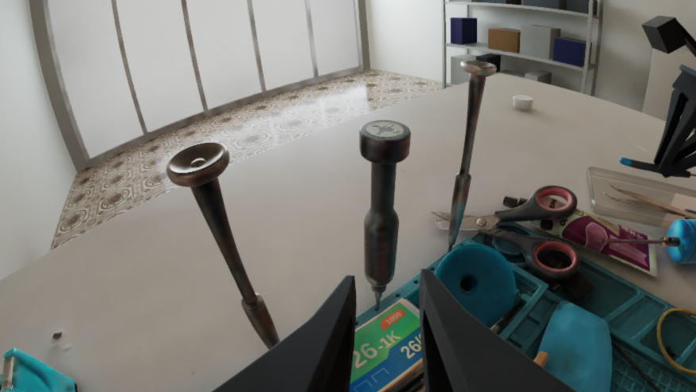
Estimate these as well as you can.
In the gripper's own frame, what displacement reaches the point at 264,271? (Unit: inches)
3.4 inches to the left / 2.7 inches down / 3.1 inches forward
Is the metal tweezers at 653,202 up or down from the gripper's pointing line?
down
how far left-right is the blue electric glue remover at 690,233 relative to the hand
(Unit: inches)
9.0 inches to the right
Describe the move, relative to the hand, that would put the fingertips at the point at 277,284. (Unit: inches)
2.9 inches to the left / 2.8 inches down / 2.6 inches forward
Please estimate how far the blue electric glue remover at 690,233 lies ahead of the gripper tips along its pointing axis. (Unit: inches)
1.8 inches
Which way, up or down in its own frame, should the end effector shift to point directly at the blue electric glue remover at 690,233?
down
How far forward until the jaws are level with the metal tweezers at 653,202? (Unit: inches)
4.6 inches
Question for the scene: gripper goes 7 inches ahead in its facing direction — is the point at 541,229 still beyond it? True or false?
false
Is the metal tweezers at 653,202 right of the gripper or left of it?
right
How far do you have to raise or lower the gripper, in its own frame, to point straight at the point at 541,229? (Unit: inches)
1.9 inches down
